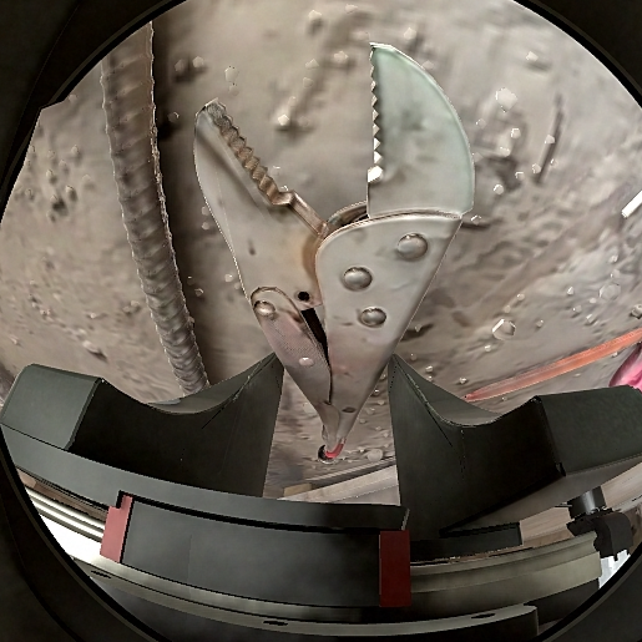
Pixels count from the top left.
Tell me how far into the scene the orange pencil @ (478, 394) sits, measured from the camera. In millimetres, please. Answer in JSON. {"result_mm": 209}
what is distance of the ribbed steel bar @ (147, 248) to the camera
In millimetres, please. Answer in JSON. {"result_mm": 123}
Range to the point at (216, 304), in millimetres? Answer in JSON. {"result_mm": 171}
